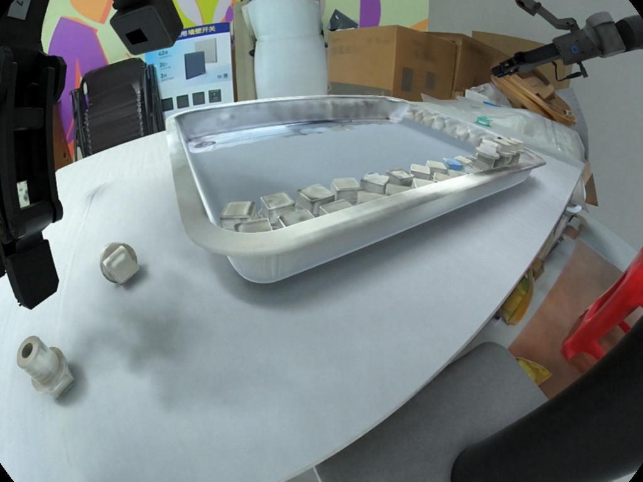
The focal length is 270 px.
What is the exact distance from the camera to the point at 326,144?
1.093 feet

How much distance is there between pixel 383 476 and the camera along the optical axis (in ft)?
0.978

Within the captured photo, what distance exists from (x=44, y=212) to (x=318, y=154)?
281mm

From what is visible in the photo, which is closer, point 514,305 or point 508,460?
point 508,460

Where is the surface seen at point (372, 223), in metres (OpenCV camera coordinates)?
(0.029, -0.010, 0.148)

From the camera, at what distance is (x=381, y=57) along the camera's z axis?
3.623 ft

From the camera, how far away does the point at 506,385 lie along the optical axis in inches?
15.79

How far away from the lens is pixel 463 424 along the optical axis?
13.97 inches

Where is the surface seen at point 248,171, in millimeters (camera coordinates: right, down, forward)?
(-74, -71, 261)

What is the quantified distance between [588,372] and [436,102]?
1.194 m

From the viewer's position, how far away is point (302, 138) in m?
0.351

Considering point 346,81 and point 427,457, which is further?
point 346,81

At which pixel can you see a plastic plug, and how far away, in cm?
(53, 382), 6.8 cm

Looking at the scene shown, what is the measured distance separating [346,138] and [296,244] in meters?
0.300

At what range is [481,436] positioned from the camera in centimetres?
32.9

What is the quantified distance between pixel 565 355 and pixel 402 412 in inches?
32.29

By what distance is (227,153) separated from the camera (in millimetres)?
300

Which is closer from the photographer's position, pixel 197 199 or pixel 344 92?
pixel 197 199
